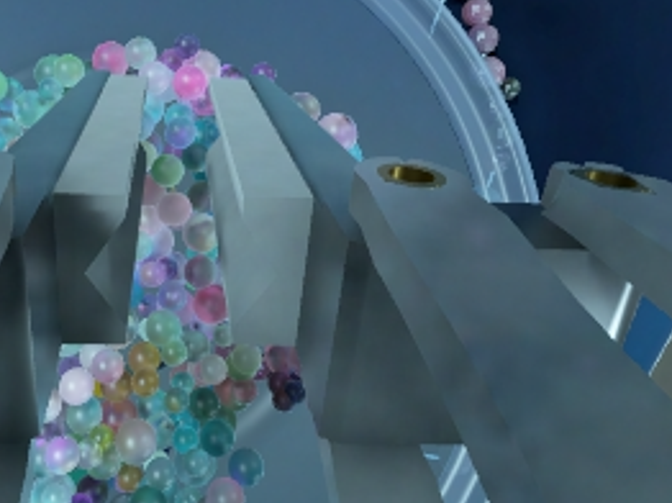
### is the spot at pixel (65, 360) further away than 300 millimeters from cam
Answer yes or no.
No.

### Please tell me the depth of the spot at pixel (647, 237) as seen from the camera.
About 4.9 centimeters from the camera.

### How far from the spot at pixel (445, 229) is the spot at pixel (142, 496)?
Roughly 10.5 centimeters.

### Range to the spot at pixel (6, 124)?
Around 12.4 centimeters.

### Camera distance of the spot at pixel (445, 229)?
4.5 centimeters from the camera.

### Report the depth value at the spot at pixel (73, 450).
Roughly 11.7 centimeters from the viewpoint.

